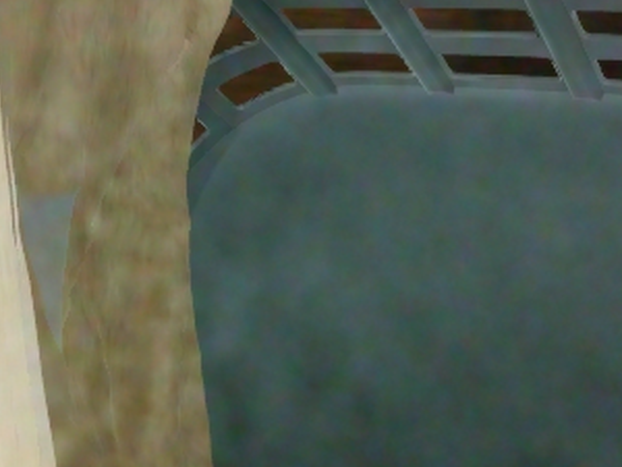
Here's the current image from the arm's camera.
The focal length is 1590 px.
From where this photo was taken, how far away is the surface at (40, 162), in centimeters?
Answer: 10.1
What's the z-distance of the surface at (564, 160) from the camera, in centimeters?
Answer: 39.0
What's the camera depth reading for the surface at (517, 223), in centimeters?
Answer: 39.0
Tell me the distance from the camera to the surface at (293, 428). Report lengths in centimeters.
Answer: 39.7
